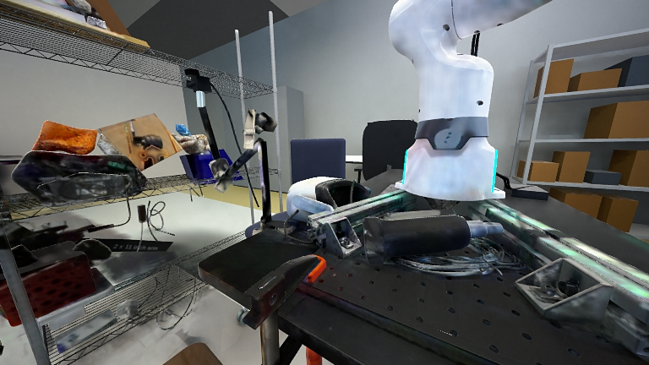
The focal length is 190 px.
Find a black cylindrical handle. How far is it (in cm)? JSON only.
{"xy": [423, 226], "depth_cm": 23.8}
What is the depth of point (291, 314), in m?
0.189
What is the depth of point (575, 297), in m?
0.159
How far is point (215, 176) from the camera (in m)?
0.401
